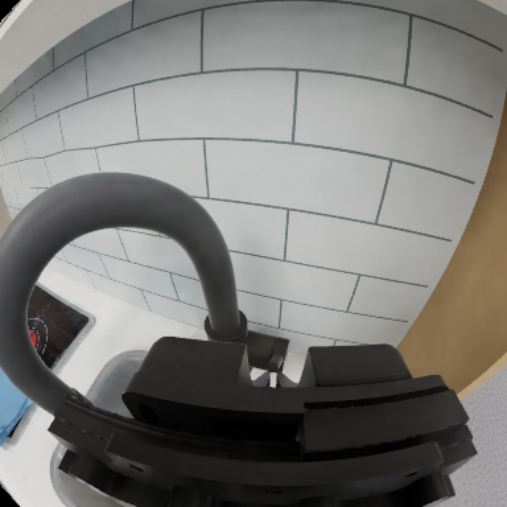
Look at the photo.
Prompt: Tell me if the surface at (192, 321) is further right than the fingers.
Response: no

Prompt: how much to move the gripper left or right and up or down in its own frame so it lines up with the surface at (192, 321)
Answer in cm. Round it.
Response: left 9 cm, then down 3 cm

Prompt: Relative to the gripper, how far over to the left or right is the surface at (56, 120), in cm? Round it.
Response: left 19 cm

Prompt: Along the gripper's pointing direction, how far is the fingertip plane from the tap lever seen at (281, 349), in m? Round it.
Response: 0.03 m

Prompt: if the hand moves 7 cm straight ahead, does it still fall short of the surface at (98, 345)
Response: no

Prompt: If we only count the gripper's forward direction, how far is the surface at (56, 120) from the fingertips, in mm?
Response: 58 mm

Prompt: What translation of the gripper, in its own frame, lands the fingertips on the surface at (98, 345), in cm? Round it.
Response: left 19 cm, then down 4 cm, then forward 5 cm

